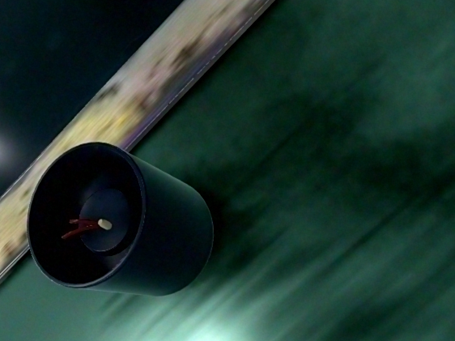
The scene depth at the black cylinder at (x=135, y=230) is 220 mm.
In real life, the black cylinder at (x=135, y=230) is about 89 mm long.
The width across the black cylinder at (x=135, y=230) works out to 59 mm.
